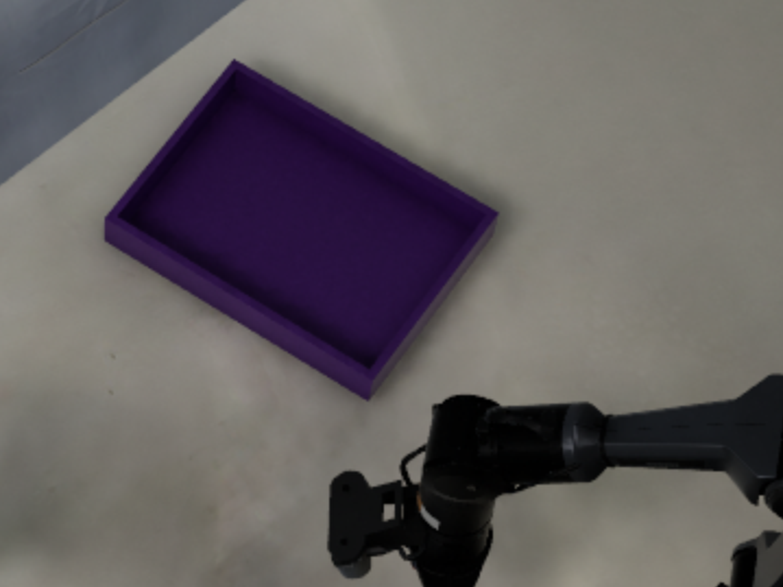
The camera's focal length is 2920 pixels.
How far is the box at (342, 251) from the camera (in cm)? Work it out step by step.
Real size ≈ 28.5 cm
Edge pixels: (166, 144), (437, 309)
Size in pixels = √((437 - 166)² + (309 - 144)²) = 317 px
Depth = focal length × real size / size in pixels = 2920 × 28.5 / 317 = 262.5 cm
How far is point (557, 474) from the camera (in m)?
2.044
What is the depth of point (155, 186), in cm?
260.0
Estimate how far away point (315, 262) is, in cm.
256.5
